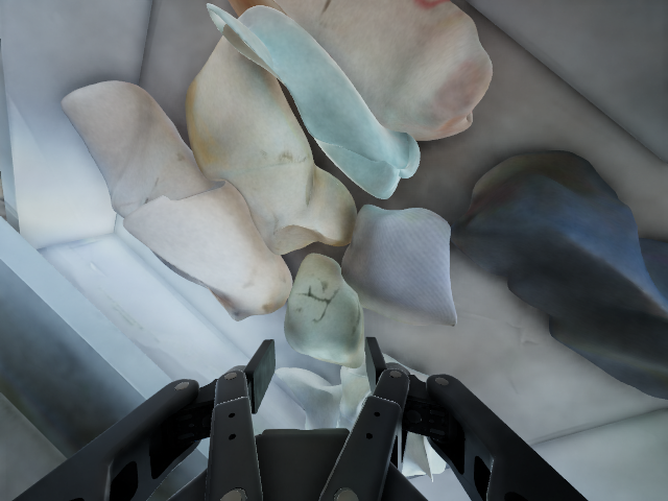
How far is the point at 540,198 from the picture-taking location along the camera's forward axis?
0.09 meters

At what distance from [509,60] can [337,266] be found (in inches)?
5.44

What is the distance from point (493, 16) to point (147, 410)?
0.22m

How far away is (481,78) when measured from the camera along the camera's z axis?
74mm

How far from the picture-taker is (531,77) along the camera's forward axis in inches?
4.33

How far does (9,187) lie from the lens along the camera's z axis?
0.576 feet

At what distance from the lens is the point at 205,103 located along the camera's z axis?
0.457 feet

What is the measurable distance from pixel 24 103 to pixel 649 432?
0.43 m

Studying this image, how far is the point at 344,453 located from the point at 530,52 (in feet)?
0.58

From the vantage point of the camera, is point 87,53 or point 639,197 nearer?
point 639,197

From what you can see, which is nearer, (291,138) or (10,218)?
(291,138)

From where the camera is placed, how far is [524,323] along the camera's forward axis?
0.485 ft

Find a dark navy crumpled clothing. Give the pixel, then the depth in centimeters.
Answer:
(620, 305), 8.3 centimeters

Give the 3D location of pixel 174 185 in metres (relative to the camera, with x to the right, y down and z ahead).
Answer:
(-0.105, -0.043, 0.153)

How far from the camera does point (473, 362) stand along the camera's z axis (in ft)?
0.55

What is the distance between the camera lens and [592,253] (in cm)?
7.3

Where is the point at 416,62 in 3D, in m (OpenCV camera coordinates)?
(0.037, -0.083, 0.102)

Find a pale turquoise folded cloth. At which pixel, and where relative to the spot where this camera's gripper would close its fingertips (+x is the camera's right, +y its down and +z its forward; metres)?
[367,140], offset (0.023, -0.111, -0.060)

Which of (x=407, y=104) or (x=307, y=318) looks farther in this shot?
(x=307, y=318)
